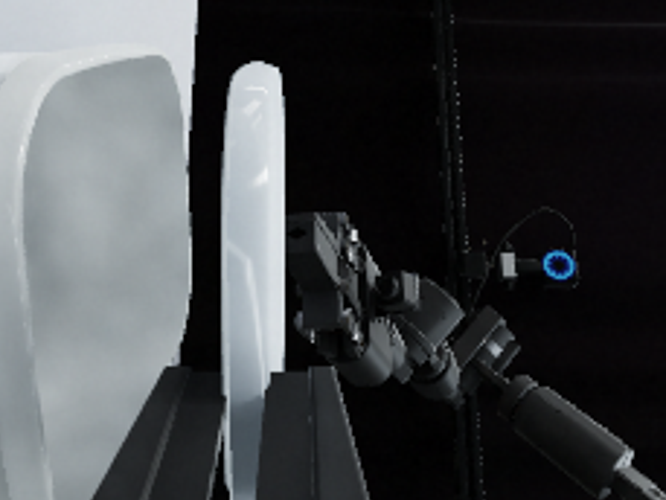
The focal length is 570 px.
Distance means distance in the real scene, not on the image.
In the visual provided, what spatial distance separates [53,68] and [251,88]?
3.9cm

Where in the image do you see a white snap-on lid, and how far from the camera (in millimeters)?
(248, 257), 93 millimeters

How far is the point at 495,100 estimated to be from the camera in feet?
3.99

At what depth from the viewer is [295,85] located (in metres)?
1.24

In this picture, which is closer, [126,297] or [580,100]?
[126,297]

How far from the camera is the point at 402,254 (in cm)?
116.8

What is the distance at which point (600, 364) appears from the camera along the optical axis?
1.16 metres

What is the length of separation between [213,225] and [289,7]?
0.54 metres

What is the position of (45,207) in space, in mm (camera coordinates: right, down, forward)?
(-113, -17, 215)

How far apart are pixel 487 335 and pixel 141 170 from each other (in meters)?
0.72

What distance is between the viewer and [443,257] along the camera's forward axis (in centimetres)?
115.0

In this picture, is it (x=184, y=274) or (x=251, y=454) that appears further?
(x=184, y=274)

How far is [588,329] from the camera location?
120.0 centimetres

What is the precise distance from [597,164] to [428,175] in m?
0.36

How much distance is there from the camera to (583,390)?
117.4cm

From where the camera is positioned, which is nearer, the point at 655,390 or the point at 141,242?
the point at 141,242

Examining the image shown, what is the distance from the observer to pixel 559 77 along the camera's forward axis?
4.105 feet

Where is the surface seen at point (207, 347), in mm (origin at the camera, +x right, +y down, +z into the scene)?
(-253, 187, 1164)
